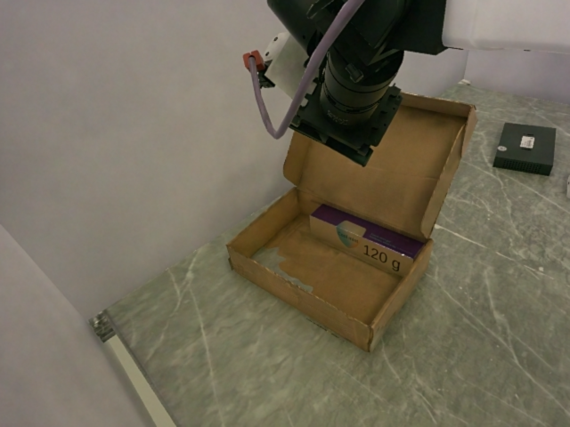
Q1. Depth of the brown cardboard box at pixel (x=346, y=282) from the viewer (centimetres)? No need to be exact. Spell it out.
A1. Fifty-eight centimetres.

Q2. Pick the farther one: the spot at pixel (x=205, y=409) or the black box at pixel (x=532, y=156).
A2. The black box at pixel (x=532, y=156).

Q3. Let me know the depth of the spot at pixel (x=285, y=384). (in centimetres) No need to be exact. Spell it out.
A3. Forty-six centimetres.

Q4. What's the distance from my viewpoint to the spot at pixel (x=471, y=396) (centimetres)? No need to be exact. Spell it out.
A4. Forty-three centimetres.

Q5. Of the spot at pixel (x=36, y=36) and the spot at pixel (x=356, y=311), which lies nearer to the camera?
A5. The spot at pixel (x=36, y=36).

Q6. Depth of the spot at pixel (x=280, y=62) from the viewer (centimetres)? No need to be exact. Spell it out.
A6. Thirty-eight centimetres.

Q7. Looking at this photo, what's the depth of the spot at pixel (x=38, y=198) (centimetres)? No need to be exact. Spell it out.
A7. Forty-nine centimetres.

